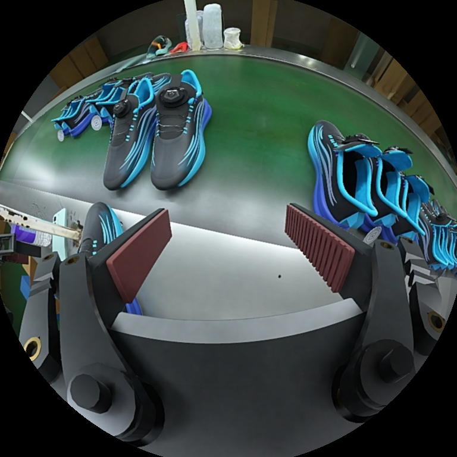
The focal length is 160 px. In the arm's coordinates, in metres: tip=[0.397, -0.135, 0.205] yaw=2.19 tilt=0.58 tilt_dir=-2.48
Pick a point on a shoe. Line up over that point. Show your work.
Shoe: at (352, 178)
Where the gripper would land: (229, 239)
Gap right in the image: about 0.247 m
Gap up in the image: about 0.099 m
Image right, in the arm's axes = (cos(yaw), sin(yaw)) = (cos(2.19), sin(2.19)) = (-0.580, 0.814)
Image up, in the arm's axes = (-sin(yaw), cos(yaw)) = (-0.814, -0.580)
Move = gap right * image right + gap up * image up = 0.247 * (-0.580, 0.814) + 0.099 * (-0.814, -0.580) = (-0.224, 0.144) m
Target = tip + move = (0.397, -0.135) + (-0.224, 0.144) = (0.173, 0.009) m
Distance to move = sqrt((-0.224)^2 + 0.144^2) = 0.266 m
Already lined up (within 0.02 m)? 0.266 >= 0.02, so no
